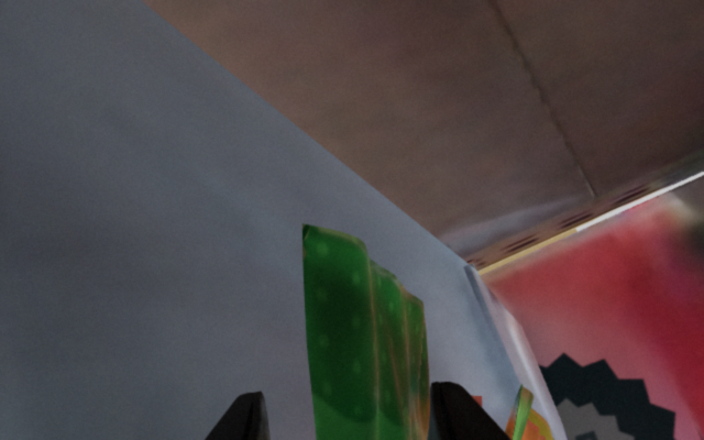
(1) how far away is the spot at pixel <352, 411> from the camera in this shot
1: 5.8 in
2: 3.2 in
Solution: 1
(2) Give the 3D distance separating the spot at pixel <460, 417> and the spot at pixel <391, 336>.
1: 3.8 in
2: 2.6 in
Solution: 1
(3) The spot at pixel <348, 281> is how far from the camera?
1: 1.5 in
2: 3.0 in
3: 5.9 in
Solution: 3
(4) how far away is the spot at pixel <391, 336> from the camera in this shot
1: 7.3 in
2: 13.1 in
3: 23.4 in
Solution: 1
(5) does the camera sit more than 14 in from the spot at pixel <667, 189>
1: No
2: Yes
Solution: 2
